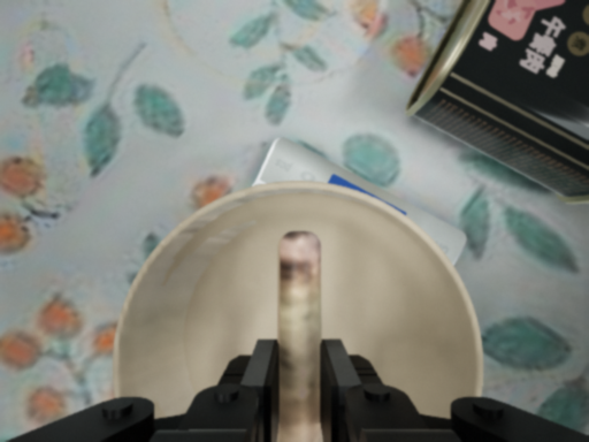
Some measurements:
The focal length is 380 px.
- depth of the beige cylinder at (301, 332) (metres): 0.104
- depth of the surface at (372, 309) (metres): 0.163
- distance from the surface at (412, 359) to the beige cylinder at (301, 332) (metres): 0.070
